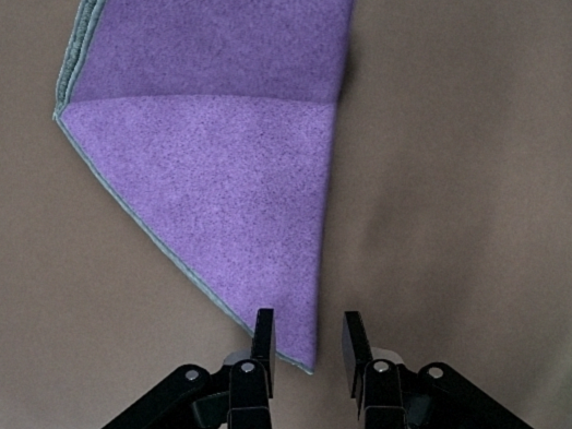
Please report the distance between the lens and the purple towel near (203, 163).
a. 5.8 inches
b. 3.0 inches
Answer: a
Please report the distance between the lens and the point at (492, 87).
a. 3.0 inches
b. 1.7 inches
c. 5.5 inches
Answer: c
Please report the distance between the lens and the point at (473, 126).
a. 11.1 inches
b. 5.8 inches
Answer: b
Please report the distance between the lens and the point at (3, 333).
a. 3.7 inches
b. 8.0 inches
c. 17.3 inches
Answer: b
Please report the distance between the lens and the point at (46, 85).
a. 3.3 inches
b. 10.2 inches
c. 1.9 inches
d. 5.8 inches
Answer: d
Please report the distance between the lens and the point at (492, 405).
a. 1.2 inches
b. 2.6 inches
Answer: b
